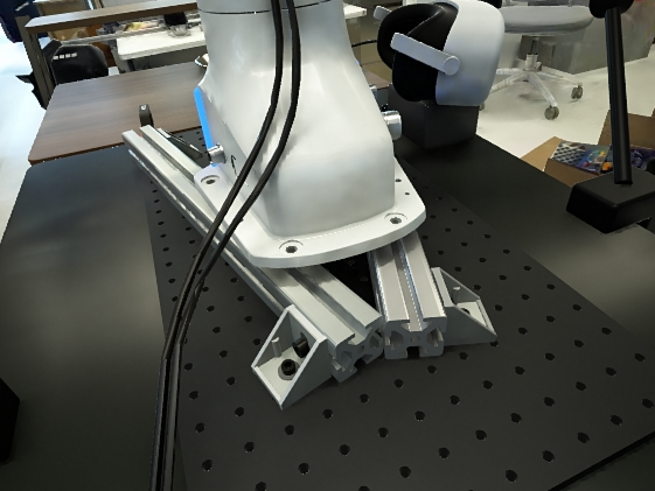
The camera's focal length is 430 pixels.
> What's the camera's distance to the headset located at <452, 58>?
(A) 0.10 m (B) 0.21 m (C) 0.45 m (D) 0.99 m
(C)
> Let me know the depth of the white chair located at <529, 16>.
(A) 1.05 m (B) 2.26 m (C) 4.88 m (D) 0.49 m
(B)
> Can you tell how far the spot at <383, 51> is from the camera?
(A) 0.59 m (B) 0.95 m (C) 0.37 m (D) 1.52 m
(A)
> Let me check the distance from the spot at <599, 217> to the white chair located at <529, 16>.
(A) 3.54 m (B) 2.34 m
(B)
